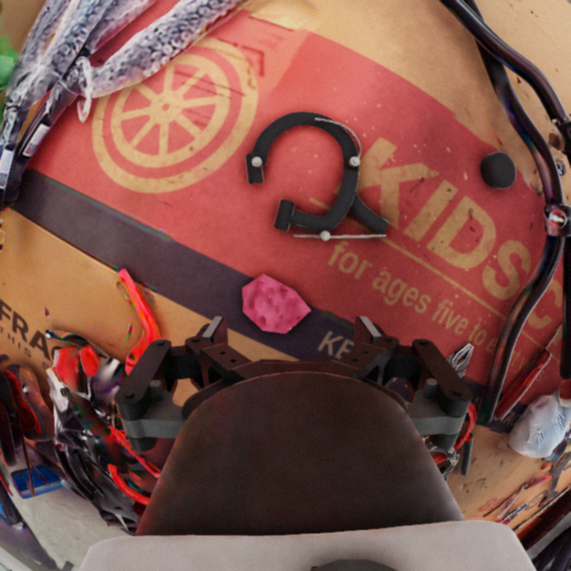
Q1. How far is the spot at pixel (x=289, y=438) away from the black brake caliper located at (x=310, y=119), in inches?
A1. Straight line: 9.3 inches.

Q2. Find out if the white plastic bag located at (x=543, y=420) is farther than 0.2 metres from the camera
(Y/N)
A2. Y

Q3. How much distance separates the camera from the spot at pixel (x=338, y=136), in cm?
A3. Roughly 21.9 centimetres from the viewpoint.

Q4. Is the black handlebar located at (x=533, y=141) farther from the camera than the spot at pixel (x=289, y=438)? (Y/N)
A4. Y

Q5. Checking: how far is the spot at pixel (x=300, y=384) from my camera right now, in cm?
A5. Maybe 6.2 centimetres.

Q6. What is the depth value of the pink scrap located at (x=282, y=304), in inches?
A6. Looks like 9.8 inches.

